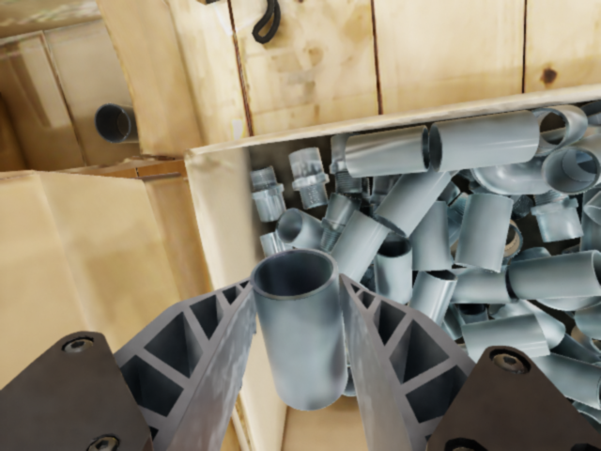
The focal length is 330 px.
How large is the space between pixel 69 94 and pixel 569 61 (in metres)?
0.41

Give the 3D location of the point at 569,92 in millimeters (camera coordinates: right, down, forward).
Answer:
(120, -60, 150)

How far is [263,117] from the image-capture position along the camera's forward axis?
28.4 cm

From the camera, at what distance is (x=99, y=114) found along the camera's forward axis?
0.24 meters

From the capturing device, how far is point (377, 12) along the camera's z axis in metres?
0.26

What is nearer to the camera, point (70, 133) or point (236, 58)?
point (236, 58)

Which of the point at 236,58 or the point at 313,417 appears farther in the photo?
the point at 313,417

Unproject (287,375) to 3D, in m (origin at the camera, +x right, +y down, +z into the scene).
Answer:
(-0.004, 0.048, 0.108)

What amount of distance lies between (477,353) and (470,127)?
15.7cm

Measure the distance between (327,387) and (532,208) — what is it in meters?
0.22

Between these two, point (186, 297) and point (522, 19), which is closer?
point (186, 297)

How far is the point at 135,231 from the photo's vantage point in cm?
16.3

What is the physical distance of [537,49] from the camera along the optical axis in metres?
0.26

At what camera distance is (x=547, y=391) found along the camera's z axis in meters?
0.05

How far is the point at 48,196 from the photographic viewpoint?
11.6 cm

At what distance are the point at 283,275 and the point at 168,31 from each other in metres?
0.24

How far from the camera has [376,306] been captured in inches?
3.37
